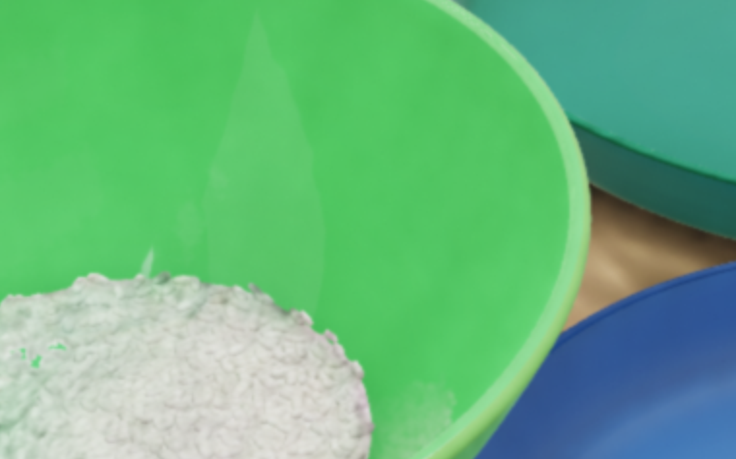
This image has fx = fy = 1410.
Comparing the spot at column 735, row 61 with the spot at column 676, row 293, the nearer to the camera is the spot at column 676, row 293.
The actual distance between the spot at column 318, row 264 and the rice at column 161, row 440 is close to 1.7 inches.
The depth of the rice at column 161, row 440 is 9.3 inches.
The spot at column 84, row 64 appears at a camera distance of 10.4 inches.
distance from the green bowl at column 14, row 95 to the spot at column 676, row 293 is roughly 5.0 inches
